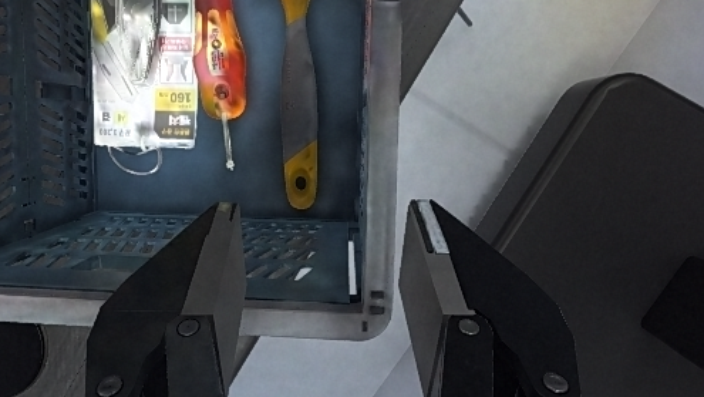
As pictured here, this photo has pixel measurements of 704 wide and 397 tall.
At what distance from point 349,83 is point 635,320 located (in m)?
0.792

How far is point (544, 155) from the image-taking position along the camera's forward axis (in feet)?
2.755

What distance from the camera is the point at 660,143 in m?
0.805

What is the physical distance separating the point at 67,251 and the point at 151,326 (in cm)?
16.5

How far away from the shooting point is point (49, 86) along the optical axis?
0.254 meters

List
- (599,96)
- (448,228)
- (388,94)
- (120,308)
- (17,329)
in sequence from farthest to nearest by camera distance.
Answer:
(599,96)
(17,329)
(388,94)
(448,228)
(120,308)

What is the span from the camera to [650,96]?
0.792m

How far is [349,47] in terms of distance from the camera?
291 mm

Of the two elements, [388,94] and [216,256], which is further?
[388,94]

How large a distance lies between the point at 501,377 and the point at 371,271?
0.071m

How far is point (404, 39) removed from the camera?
0.295m

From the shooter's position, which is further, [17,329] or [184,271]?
[17,329]

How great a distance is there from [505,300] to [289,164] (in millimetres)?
210

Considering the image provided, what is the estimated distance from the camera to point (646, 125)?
800 mm

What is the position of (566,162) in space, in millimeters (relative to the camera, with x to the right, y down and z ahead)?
(358, -61, 810)

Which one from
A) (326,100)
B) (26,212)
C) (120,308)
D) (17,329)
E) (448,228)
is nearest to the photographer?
(120,308)

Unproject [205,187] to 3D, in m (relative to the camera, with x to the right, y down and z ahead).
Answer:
(-0.100, -0.008, 0.306)

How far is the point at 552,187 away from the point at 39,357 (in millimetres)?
762

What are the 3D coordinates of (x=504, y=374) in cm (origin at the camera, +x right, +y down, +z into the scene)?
(2.8, 3.3, 9.2)

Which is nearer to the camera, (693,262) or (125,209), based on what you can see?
(125,209)

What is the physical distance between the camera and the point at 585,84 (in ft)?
2.802

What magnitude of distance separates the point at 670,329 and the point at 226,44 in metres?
0.832

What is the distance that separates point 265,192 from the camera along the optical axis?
306 millimetres
